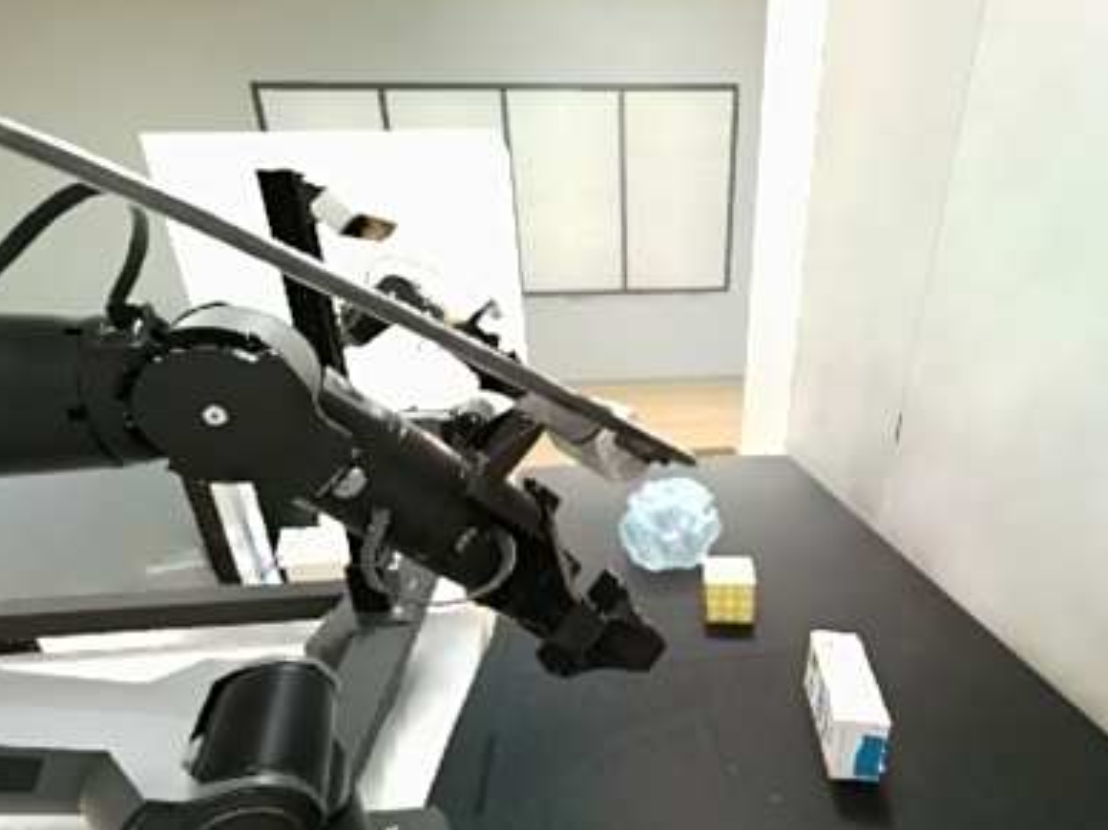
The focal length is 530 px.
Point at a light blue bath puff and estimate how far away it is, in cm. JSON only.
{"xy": [685, 536], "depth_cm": 70.2}
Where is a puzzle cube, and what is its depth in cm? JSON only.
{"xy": [728, 599], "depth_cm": 62.3}
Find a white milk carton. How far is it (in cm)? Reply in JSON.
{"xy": [846, 702], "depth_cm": 43.4}
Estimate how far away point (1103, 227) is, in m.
0.466
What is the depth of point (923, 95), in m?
0.703
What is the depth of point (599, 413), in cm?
11.3
